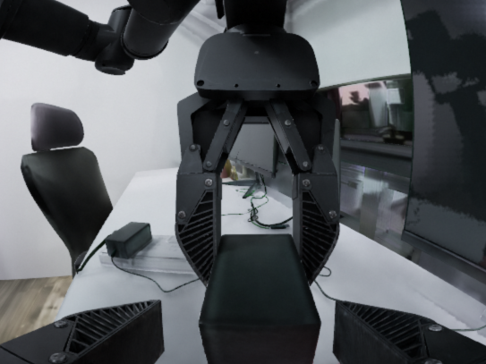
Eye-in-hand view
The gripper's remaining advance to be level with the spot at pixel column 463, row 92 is 3.2cm.
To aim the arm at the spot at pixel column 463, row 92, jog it 19.6cm to the right and 17.0cm up.
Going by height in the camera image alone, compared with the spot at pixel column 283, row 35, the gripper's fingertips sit lower.
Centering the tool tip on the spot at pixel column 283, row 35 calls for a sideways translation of 1.6cm to the right.
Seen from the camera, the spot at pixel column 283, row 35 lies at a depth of 13.5cm.
